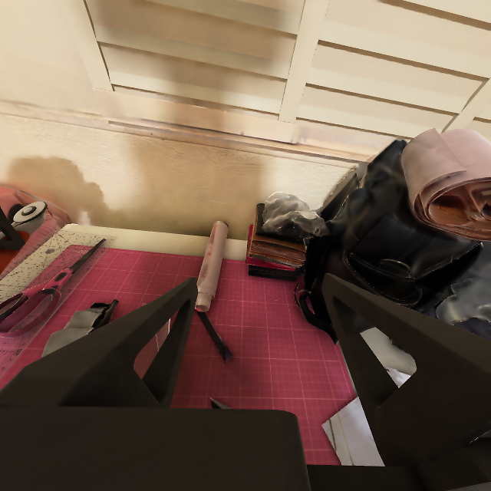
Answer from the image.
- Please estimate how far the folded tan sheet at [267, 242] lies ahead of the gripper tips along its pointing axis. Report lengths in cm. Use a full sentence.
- To be level with the folded tan sheet at [267, 242], the gripper must still advance 19.7 cm.
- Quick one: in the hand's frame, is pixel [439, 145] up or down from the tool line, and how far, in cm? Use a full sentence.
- In the tool frame, the up-or-down offset from the tool line to pixel [439, 145] is 8.7 cm up.
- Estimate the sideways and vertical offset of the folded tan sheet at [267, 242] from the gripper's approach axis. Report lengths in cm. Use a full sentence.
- The sideways and vertical offset from the gripper's axis to the folded tan sheet at [267, 242] is 3.1 cm right and 7.6 cm down.
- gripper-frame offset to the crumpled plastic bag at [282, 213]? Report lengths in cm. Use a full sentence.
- In the end effector's own frame, reaching the crumpled plastic bag at [282, 213] takes a move of 6.1 cm right, 2.6 cm down and 22.7 cm forward.
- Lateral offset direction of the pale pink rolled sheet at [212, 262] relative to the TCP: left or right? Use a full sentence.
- With the gripper as reference, the pale pink rolled sheet at [212, 262] sits to the left.
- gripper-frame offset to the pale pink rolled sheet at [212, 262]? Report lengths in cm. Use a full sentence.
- In the end effector's own frame, reaching the pale pink rolled sheet at [212, 262] takes a move of 8.5 cm left, 13.2 cm down and 20.7 cm forward.
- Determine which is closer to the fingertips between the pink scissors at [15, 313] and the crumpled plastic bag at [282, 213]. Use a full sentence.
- If you compare the pink scissors and the crumpled plastic bag at [282, 213], the one nearest the gripper jaws is the crumpled plastic bag.
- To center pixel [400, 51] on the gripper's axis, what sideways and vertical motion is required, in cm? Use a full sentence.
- Before approaching pixel [400, 51], the arm must first move 21.9 cm right and 21.1 cm up.
